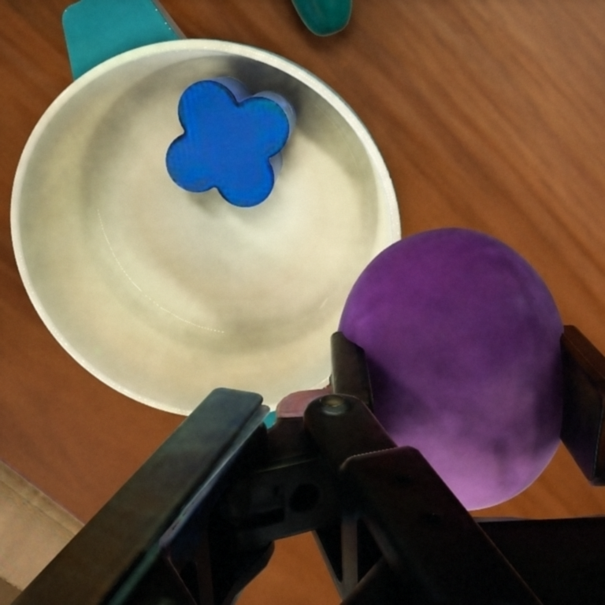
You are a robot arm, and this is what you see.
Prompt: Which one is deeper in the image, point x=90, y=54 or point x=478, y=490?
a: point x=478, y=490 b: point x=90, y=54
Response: b

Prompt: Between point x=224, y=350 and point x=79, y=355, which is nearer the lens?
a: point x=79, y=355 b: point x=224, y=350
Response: a

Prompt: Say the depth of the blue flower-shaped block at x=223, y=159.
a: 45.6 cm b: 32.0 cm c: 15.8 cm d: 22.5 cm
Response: d

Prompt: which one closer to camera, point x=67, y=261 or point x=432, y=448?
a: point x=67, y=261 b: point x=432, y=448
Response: b

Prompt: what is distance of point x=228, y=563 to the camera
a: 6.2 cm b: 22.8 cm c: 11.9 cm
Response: c

